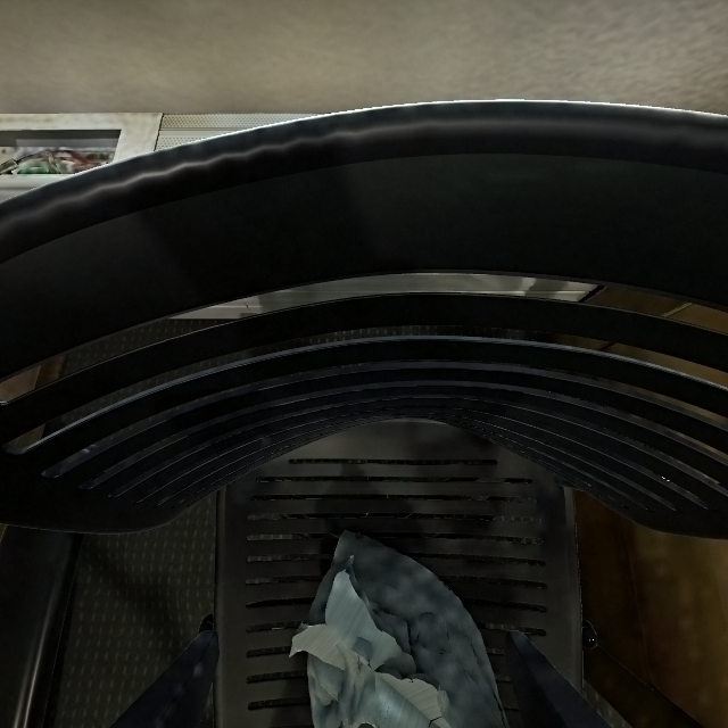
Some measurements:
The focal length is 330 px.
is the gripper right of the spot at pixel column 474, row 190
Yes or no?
no
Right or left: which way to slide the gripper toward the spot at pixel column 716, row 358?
right
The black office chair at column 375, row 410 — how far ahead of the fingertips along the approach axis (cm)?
approx. 16.0 centimeters
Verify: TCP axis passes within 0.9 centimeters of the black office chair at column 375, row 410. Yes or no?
no
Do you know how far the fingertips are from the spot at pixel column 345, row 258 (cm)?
approx. 12.6 centimeters
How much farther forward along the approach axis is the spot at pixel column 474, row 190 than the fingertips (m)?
approx. 0.033 meters
